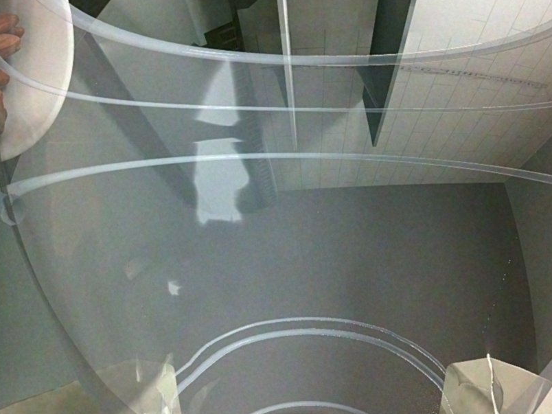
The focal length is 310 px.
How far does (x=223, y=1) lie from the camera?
844 millimetres

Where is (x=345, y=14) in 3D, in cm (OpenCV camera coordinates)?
(24.3, -73.1, 99.5)

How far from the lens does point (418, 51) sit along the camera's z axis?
1.120 metres

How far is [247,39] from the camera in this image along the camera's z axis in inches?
43.92

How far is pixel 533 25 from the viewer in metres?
0.837

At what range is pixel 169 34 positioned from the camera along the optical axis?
0.894 meters

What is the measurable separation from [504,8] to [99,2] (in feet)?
4.458

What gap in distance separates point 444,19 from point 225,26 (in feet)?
2.746

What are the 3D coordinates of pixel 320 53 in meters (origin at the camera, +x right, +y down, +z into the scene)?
(0.172, -0.648, 1.182)

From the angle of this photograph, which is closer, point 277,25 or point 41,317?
point 41,317

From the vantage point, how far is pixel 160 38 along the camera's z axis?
2.959 ft

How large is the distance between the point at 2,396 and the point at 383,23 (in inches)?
69.05

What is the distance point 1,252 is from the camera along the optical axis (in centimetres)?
71.3

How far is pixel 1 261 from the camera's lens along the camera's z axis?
0.708m

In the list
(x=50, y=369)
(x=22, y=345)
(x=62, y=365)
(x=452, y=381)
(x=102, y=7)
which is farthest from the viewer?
(x=62, y=365)

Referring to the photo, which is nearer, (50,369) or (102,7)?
(102,7)

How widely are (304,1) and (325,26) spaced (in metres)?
0.141
